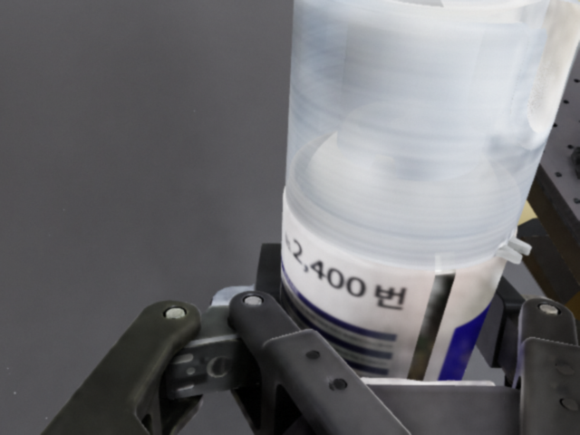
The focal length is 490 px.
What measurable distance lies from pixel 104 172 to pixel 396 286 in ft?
1.25

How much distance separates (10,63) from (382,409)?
58.0 cm

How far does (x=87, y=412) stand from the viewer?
0.08 meters

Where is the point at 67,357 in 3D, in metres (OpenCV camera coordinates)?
(-0.152, 0.095, 0.330)

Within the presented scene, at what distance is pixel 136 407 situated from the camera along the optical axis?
0.09 meters

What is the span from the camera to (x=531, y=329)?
11.1 cm

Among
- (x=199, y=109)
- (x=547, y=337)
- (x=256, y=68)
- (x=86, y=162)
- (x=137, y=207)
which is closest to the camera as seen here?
(x=547, y=337)

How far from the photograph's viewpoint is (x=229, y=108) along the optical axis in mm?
494

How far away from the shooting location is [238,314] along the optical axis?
11.4 centimetres

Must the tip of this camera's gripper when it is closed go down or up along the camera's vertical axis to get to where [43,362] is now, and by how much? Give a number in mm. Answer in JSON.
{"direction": "down", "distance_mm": 81}

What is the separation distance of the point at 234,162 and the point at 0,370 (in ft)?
0.80

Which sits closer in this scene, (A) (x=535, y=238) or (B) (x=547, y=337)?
(B) (x=547, y=337)

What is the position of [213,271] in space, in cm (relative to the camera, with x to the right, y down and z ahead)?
(-5.9, 4.2, 37.6)

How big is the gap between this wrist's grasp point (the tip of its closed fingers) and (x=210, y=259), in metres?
0.23

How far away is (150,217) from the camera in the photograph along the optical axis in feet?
1.33

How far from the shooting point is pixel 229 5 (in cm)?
61.4

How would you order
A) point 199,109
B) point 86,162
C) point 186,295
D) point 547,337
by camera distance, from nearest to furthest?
1. point 547,337
2. point 186,295
3. point 86,162
4. point 199,109

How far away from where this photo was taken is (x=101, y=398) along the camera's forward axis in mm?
86

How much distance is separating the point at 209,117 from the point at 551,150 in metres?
0.32

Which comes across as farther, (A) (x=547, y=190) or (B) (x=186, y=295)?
(A) (x=547, y=190)

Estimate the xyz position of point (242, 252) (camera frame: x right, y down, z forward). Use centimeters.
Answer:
(-3.8, 2.8, 38.8)

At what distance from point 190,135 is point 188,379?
379 mm

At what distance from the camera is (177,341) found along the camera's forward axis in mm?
105

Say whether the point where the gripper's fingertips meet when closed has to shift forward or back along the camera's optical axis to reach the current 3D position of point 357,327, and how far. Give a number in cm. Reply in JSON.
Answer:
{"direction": "back", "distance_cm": 5.4}

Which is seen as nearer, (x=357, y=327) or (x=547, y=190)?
(x=357, y=327)

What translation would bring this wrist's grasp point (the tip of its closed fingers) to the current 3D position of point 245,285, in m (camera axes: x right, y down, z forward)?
(-0.061, 0.035, 0.199)

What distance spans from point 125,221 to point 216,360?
312 mm
